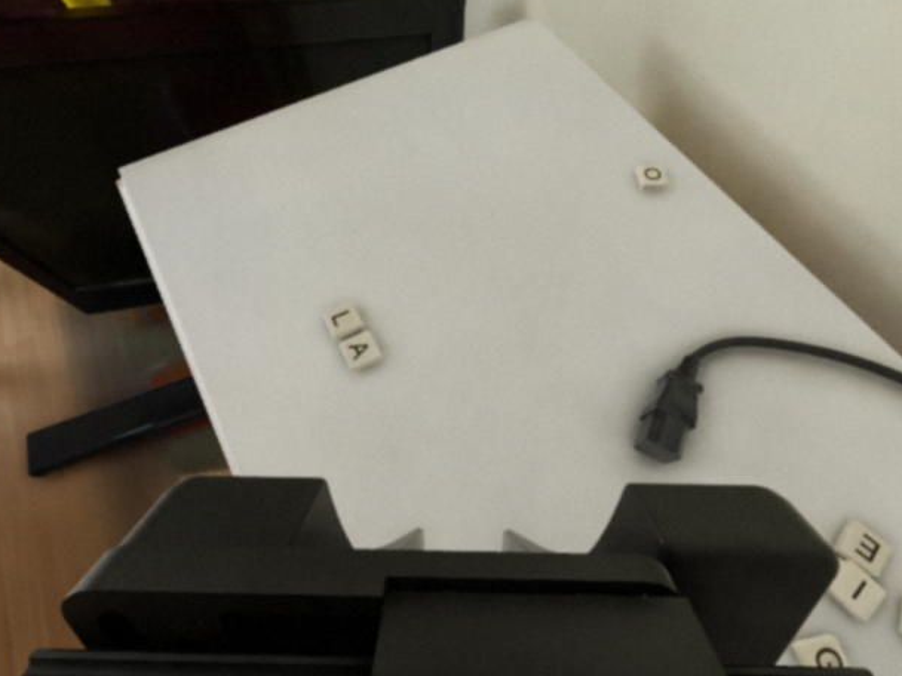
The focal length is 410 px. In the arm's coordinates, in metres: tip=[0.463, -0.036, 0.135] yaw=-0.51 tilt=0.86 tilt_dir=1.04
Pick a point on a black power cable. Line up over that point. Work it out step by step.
Black power cable: pixel (668, 411)
Spot straight below the gripper: (459, 536)
Offset right in the picture ≈ 0.103 m
Offset up in the picture ≈ 0.060 m
Picture right, in the arm's axes = (cos(yaw), sin(yaw)) = (cos(-0.51), sin(-0.51)) = (0.873, -0.488)
Picture up, in the arm's axes = (-sin(yaw), cos(yaw)) = (0.488, 0.873)
Move = offset right × picture right + offset up × picture up = 0.103 × (0.873, -0.488) + 0.060 × (0.488, 0.873) = (0.119, 0.002) m
Target = tip + move = (0.463, -0.036) + (0.119, 0.002) = (0.582, -0.034) m
Length of the move = √(0.119² + 0.002²) = 0.119 m
Lined up before moving (within 0.02 m)? 0.119 ≥ 0.02, so no
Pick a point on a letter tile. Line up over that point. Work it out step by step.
Letter tile: pixel (358, 352)
Spot straight below the gripper: (459, 536)
Offset right in the picture ≈ -0.059 m
Offset up in the picture ≈ 0.095 m
Picture right, in the arm's axes = (cos(yaw), sin(yaw)) = (cos(-0.51), sin(-0.51)) = (0.873, -0.488)
Picture up, in the arm's axes = (-sin(yaw), cos(yaw)) = (0.488, 0.873)
Move = offset right × picture right + offset up × picture up = -0.059 × (0.873, -0.488) + 0.095 × (0.488, 0.873) = (-0.005, 0.112) m
Target = tip + move = (0.463, -0.036) + (-0.005, 0.112) = (0.458, 0.076) m
Length of the move = √((-0.005)² + 0.112²) = 0.112 m
Lined up before moving (within 0.02 m)? 0.112 ≥ 0.02, so no
